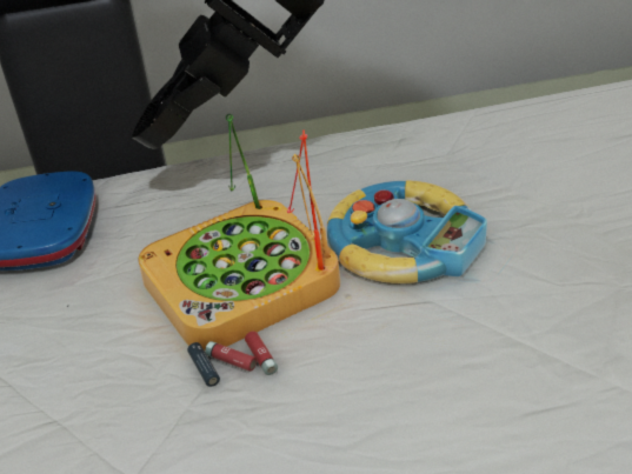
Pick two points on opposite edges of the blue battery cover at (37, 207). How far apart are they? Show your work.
Actual span ~ 5.2 cm
Edge pixels: (16, 210), (61, 205)
Span in the image = sqrt((61 - 16)**2 + (210 - 205)**2) = 45 px
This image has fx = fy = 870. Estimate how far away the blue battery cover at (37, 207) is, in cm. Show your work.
Depth = focal length * actual span / span in the image = 870 * 5.2 / 45 = 100.5 cm
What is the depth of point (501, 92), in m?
2.359
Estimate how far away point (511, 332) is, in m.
0.819
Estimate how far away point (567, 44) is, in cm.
232.2
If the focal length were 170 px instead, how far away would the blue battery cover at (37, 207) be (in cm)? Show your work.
Depth = focal length * actual span / span in the image = 170 * 5.2 / 45 = 19.6 cm
